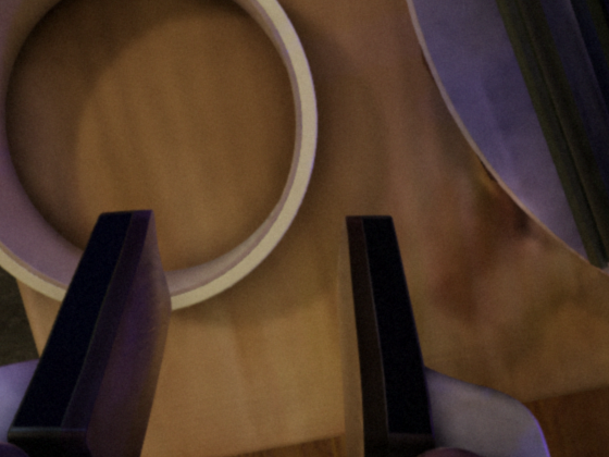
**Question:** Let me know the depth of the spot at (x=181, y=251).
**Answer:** about 153 millimeters

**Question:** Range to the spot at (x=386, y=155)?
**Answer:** about 149 millimeters

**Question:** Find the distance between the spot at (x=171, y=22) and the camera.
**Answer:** about 144 millimeters

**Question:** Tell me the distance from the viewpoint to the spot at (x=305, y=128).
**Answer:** about 123 millimeters

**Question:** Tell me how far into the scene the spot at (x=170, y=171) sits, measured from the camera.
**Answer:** about 150 millimeters

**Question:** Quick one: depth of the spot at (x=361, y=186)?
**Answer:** about 150 millimeters

